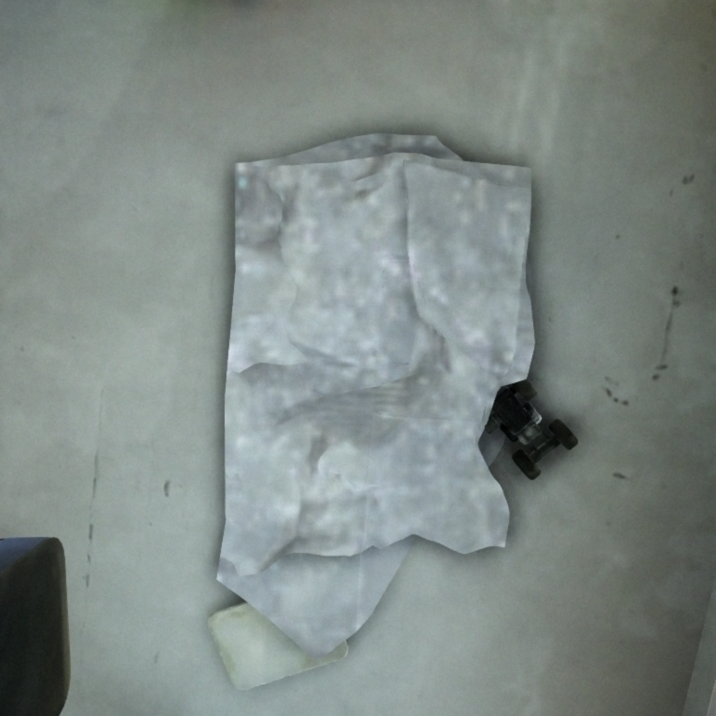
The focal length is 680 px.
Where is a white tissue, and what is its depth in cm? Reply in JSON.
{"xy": [330, 474], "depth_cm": 26.5}
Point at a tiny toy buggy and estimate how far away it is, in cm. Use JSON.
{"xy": [516, 421], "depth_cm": 25.9}
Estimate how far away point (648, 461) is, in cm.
27.5
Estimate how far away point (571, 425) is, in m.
0.273
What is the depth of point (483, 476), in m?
0.263
